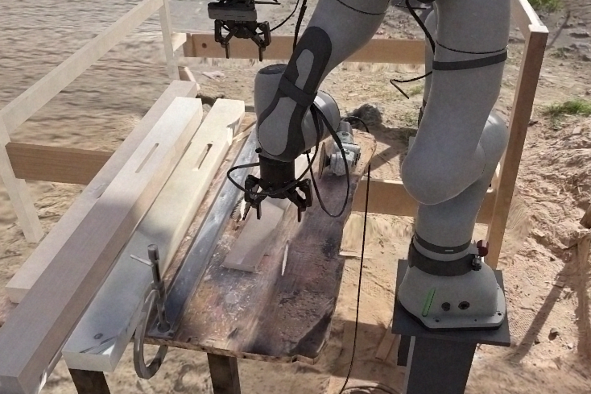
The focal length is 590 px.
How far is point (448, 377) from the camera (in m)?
1.326
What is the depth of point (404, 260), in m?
1.349
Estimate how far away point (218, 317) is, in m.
1.180
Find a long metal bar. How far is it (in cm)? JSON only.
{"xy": [196, 255], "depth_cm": 131.2}
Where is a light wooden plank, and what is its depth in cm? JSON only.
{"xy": [28, 359], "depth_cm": 96.4}
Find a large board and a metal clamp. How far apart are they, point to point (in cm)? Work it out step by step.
Large board: at (105, 322), depth ~ 108.6 cm
Metal clamp: at (159, 292), depth ~ 106.4 cm
Difference across the image ~ 12.0 cm
Depth difference = 108.6 - 106.4 = 2.2 cm
Straight-line distance = sqrt(difference across the image**2 + depth difference**2) = sqrt(12.0**2 + 2.2**2) = 12.2 cm
